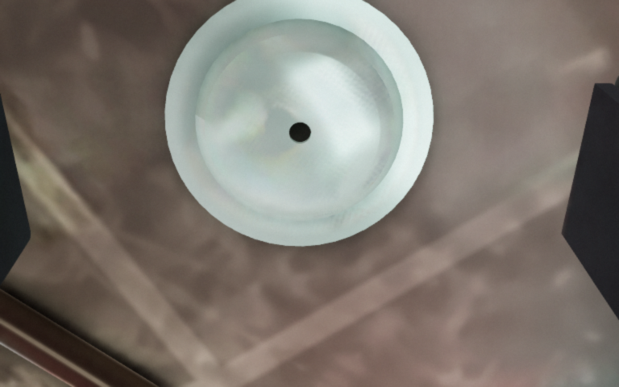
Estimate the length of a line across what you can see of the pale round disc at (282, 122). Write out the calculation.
Physical size ~ 5.0 cm
Edge pixels: (165, 122), (432, 122)
Size in the image = 432 - 165 = 267 px
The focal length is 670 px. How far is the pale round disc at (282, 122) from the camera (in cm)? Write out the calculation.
Distance from the camera = focal length * physical size / size in the image = 670 * 5.0 / 267 = 12.5 cm
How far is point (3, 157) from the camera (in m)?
0.076
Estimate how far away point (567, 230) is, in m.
0.084
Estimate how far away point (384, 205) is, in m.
0.133
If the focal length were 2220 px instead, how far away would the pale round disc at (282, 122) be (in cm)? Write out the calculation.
Distance from the camera = focal length * physical size / size in the image = 2220 * 5.0 / 267 = 41.6 cm
